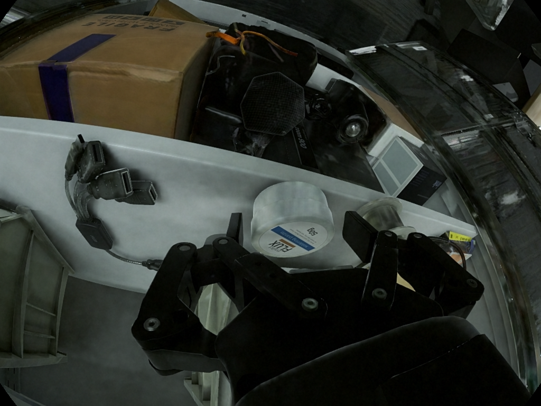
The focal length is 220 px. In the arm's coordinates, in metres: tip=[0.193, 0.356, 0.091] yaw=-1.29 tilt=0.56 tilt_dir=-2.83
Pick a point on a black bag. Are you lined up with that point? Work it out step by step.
Black bag: pixel (260, 85)
Spot straight below the gripper: (291, 203)
Offset right in the picture ≈ -0.015 m
Offset up in the picture ≈ 0.002 m
Picture right, in the arm's axes = (cos(yaw), sin(yaw)) = (cos(-1.29), sin(-1.29)) = (0.277, -0.961)
Picture up, in the arm's axes = (-sin(yaw), cos(yaw)) = (0.961, 0.277)
Move = offset right × picture right + offset up × picture up = -0.015 × (0.277, -0.961) + 0.002 × (0.961, 0.277) = (-0.002, 0.015) m
Target = tip + move = (0.193, 0.356) + (-0.002, 0.015) = (0.191, 0.371) m
Length of the move = √((-0.002)² + 0.015²) = 0.015 m
Lined up (within 0.02 m)? 0.015 < 0.02, so yes
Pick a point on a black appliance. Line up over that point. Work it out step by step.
Black appliance: pixel (335, 100)
Spot straight below the gripper: (291, 203)
Offset right in the picture ≈ 0.149 m
Offset up in the picture ≈ -0.064 m (measured in the arm's xy plane; from this camera angle, the point appears above the landing spot)
Picture right, in the arm's axes = (cos(yaw), sin(yaw)) = (cos(-1.29), sin(-1.29)) = (0.277, -0.961)
Picture up, in the arm's axes = (-sin(yaw), cos(yaw)) = (0.961, 0.277)
Move = offset right × picture right + offset up × picture up = 0.149 × (0.277, -0.961) + (-0.064) × (0.961, 0.277) = (-0.020, -0.161) m
Target = tip + move = (0.193, 0.356) + (-0.020, -0.161) = (0.173, 0.195) m
Length of the move = √((-0.020)² + (-0.161)²) = 0.162 m
Already lined up (within 0.02 m)? 0.162 ≥ 0.02, so no
